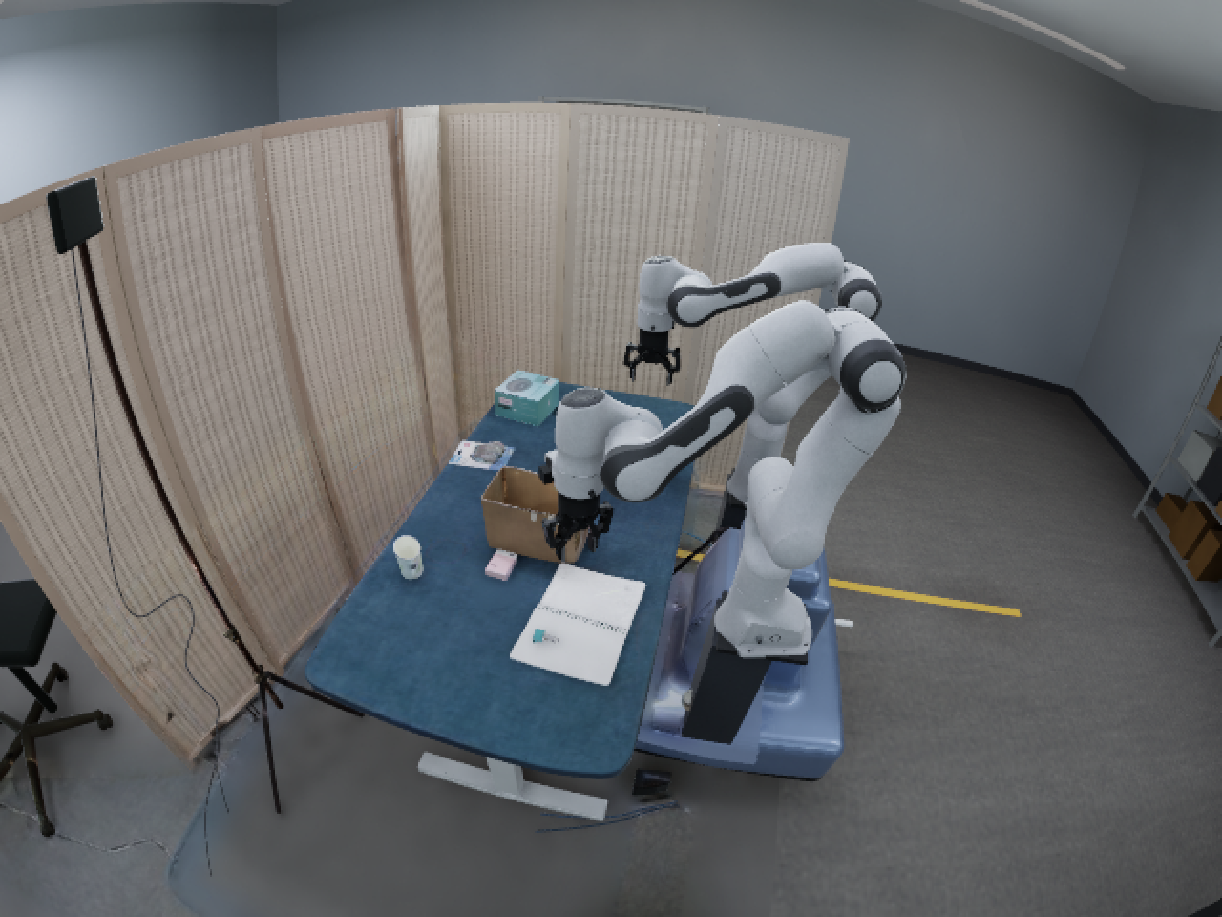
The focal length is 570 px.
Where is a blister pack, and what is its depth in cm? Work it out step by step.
Pixel: (501, 455)
Endpoints: (452, 455), (511, 455)
Span in pixels = 511 - 452 = 59 px
True span ≈ 17.7 cm
Depth = focal length × true span / span in pixels = 570 × 17.7 / 59 = 171.0 cm
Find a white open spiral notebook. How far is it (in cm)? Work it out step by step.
Pixel: (594, 608)
Endpoints: (536, 605), (624, 638)
Span in pixels = √((624 - 536)² + (638 - 605)²) = 94 px
True span ≈ 20.6 cm
Depth = focal length × true span / span in pixels = 570 × 20.6 / 94 = 124.9 cm
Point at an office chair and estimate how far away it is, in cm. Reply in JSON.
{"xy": [18, 631], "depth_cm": 111.5}
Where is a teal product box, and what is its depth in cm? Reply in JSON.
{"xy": [516, 398], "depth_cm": 179.7}
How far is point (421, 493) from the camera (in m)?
2.230
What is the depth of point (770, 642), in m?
1.142
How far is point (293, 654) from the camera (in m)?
1.796
